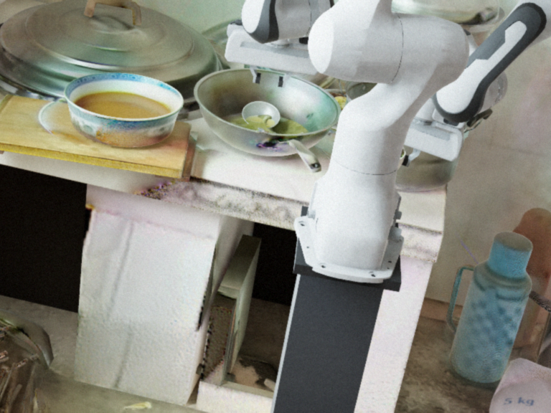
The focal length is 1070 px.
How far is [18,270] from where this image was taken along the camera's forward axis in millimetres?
2844

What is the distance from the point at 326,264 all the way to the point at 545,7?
601 millimetres

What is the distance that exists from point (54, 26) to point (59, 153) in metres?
0.528

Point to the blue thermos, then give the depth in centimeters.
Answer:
(470, 358), 283.7 centimeters

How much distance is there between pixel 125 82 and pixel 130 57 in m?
0.149

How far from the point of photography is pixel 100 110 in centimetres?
226.8

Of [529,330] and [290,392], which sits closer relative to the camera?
[290,392]

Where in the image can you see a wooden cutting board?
(9,127)

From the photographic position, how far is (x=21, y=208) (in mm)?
2754

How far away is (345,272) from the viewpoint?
166.6 centimetres

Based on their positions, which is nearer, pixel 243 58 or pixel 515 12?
pixel 515 12

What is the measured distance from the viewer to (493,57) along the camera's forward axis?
6.127ft

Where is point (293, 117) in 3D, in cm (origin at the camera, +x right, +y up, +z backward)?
(4.1, 20.7, -249.2)

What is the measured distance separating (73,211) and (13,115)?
0.515 metres

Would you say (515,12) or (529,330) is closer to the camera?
(515,12)

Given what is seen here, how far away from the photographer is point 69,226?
2752mm

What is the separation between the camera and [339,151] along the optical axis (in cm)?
170.1

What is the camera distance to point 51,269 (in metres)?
2.822

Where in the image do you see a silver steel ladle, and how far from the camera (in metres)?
(269,109), 2.475 metres

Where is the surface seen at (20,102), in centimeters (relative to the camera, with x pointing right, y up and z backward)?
(-55.4, 22.5, -232.3)
